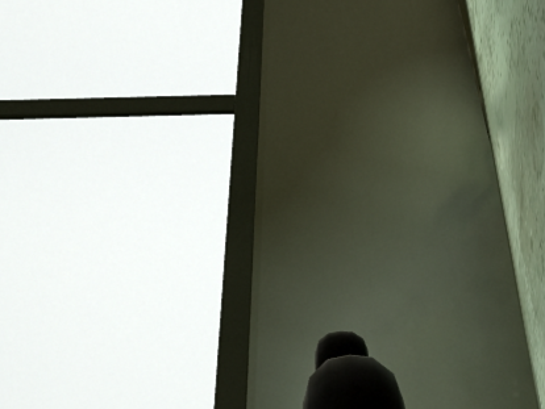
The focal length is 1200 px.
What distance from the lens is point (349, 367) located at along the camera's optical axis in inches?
4.74

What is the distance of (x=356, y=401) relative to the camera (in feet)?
0.377

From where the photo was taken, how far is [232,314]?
2012mm

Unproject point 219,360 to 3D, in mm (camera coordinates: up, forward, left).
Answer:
(-250, 1944, 84)

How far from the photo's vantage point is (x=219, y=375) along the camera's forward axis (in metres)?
1.923

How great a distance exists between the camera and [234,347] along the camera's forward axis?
6.434 feet

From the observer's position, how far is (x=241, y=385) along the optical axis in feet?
6.251

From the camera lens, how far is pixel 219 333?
78.23 inches

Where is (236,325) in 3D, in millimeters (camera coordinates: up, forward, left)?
(-199, 1995, 59)

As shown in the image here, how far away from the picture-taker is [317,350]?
23.1 centimetres

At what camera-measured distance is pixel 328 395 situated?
0.116 metres

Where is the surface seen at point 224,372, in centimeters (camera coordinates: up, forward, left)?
(-26.6, 192.6, 7.5)
